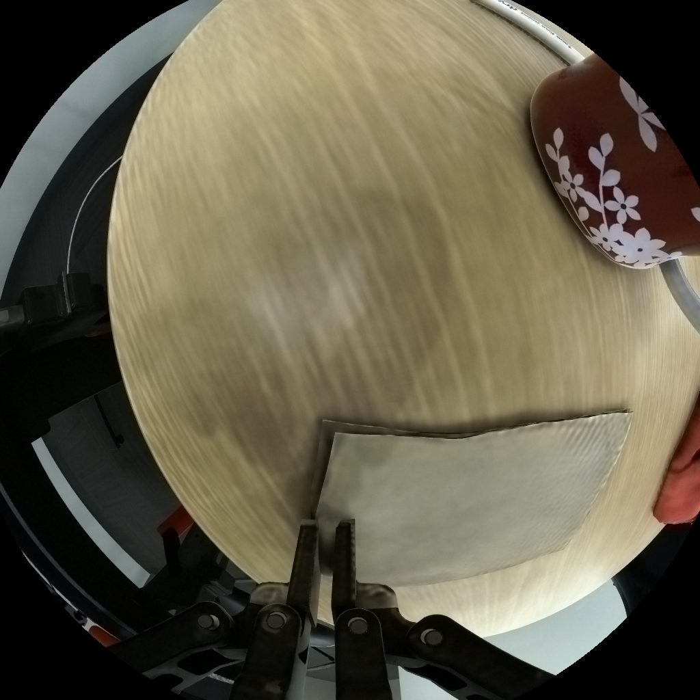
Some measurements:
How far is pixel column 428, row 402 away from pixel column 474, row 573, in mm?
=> roughly 125 millimetres
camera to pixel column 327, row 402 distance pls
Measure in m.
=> roughly 0.084 metres
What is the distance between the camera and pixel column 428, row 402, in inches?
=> roughly 3.3 inches
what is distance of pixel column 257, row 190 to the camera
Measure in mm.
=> roughly 69 millimetres
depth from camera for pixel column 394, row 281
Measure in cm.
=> roughly 7.6 centimetres
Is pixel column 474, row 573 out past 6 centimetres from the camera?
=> yes
